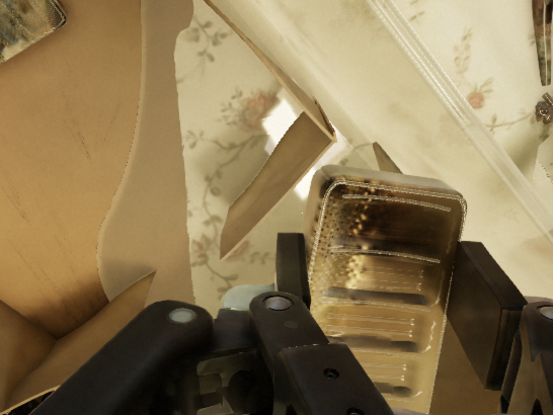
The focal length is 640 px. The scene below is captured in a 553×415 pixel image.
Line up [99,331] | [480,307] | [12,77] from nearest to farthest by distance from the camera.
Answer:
[480,307] → [12,77] → [99,331]

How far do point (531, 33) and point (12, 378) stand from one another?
0.450 meters

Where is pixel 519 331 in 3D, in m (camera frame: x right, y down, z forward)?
(0.050, 0.026, 0.131)

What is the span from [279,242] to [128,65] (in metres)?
0.315

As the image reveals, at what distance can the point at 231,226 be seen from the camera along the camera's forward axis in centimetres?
41.7

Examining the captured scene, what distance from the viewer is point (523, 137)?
49.5 centimetres

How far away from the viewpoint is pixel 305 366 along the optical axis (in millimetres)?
98

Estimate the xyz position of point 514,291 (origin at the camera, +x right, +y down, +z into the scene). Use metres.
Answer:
(0.052, 0.018, 0.140)

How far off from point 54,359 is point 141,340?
0.387 meters

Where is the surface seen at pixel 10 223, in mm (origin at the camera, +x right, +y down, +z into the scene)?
(-194, 12, 462)

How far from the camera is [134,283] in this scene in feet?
1.607

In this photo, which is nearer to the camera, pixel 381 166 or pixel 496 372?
pixel 496 372

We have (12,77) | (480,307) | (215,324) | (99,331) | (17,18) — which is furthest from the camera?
(99,331)

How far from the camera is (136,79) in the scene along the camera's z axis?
441 millimetres

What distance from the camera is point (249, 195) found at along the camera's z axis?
0.441 metres

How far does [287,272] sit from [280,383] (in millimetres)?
43

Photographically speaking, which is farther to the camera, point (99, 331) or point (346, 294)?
point (99, 331)

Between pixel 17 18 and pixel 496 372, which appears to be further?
pixel 17 18

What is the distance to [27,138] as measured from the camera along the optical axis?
443 millimetres

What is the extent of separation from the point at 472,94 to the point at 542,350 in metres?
0.395

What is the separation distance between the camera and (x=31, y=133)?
0.442m

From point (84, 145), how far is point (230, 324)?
0.355m

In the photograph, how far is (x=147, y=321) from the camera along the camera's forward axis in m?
0.116
